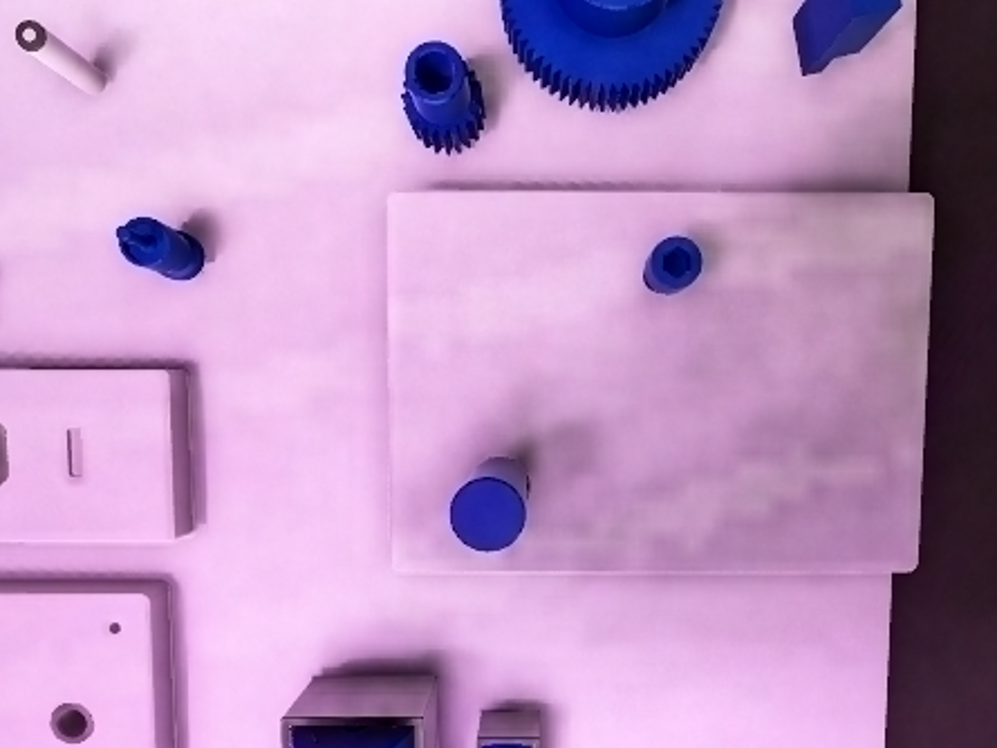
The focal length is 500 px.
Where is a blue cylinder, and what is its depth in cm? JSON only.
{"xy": [491, 487], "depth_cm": 10.5}
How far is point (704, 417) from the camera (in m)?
0.140
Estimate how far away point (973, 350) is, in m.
0.160
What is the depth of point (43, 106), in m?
0.148
